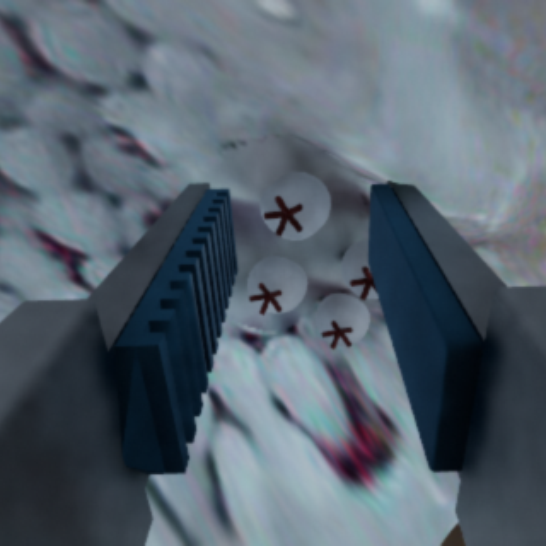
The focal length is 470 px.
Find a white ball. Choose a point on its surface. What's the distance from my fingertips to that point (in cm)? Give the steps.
Where the fingertips would meet: pixel (299, 226), depth ~ 8.7 cm
White ball: pixel (287, 284), depth ~ 10.9 cm
Ahead = object depth - fingertip depth = 10.9 - 8.7 = 2.2 cm
Right of the fingertips ~ -0.3 cm
Down from the fingertips ~ 1.1 cm
Distance = sqrt(ahead**2 + right**2 + down**2) = sqrt(2.2**2 + (-0.3)**2 + 1.1**2) = 2.5 cm
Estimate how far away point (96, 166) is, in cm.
10.3
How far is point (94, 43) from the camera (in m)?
0.082
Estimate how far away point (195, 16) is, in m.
0.071
